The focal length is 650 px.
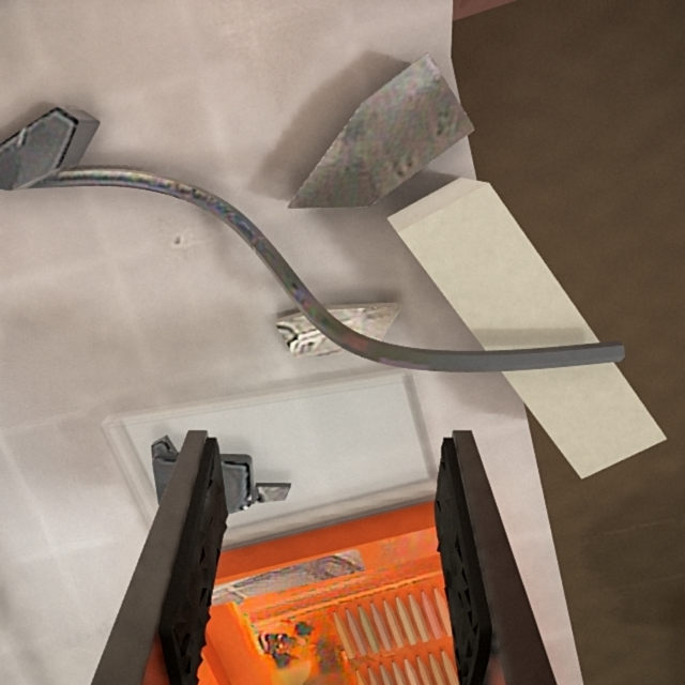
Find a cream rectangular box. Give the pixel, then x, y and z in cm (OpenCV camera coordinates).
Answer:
(448,239), at (2.7, -2.6, 16.4)

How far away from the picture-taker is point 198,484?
0.12m

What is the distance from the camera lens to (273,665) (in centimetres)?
24.1

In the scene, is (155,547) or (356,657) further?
(356,657)

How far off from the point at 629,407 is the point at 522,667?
0.337 feet

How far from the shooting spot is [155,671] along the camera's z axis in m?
0.10

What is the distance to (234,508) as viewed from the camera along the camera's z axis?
0.731 feet

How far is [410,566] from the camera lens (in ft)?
0.75

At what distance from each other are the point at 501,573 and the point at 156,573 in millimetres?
56

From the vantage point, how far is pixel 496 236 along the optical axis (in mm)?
164

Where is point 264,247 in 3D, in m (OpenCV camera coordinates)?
(-0.021, -0.026, 0.176)

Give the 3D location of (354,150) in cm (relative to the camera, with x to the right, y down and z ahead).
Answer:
(0.3, -5.2, 17.6)

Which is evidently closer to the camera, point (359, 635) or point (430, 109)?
point (430, 109)

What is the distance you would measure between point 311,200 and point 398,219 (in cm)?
2.5

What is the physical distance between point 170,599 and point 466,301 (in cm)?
10.2

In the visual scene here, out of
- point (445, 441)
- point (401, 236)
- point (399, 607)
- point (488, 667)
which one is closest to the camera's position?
point (488, 667)

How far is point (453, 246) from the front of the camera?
16.5 centimetres

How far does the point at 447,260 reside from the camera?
6.52 inches
